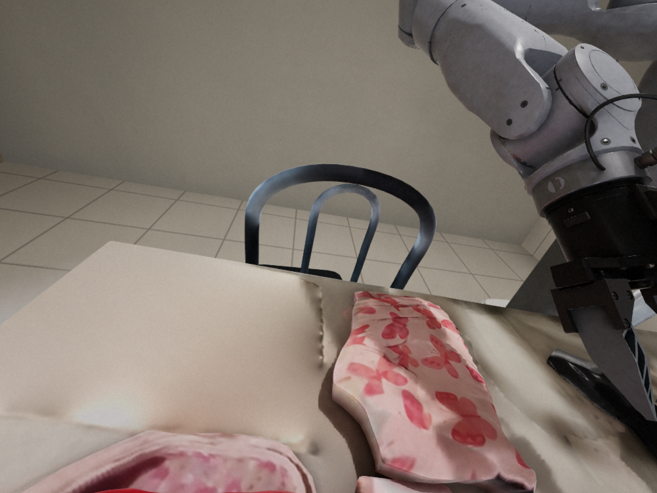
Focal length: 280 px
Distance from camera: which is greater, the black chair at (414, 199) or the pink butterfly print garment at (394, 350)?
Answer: The black chair
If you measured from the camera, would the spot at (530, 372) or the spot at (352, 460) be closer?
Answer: The spot at (352, 460)
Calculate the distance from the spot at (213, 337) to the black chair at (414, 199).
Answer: 34.6 cm
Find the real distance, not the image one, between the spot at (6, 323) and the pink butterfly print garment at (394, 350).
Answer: 44.1 cm
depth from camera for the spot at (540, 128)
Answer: 26.2 cm
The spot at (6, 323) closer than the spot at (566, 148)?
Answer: No
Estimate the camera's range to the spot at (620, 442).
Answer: 34.9 cm
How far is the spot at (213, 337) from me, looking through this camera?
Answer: 35.6 cm
